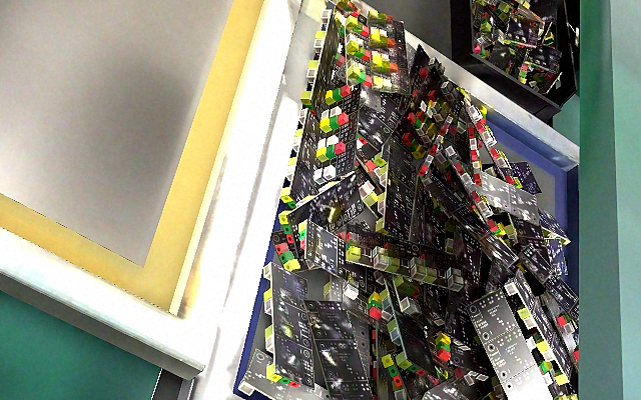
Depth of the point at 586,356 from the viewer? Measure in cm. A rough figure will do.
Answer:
It's about 28 cm away.
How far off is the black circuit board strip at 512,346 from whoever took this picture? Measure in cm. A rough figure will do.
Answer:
Roughly 81 cm.
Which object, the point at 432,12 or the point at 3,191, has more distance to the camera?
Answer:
Farther: the point at 432,12
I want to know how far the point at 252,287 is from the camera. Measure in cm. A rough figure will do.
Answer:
About 74 cm.
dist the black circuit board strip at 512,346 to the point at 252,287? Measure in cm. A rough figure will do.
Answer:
Roughly 24 cm.
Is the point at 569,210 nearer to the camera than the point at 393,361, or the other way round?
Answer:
Going with the point at 393,361.
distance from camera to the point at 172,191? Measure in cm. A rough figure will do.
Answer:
Its depth is about 75 cm.
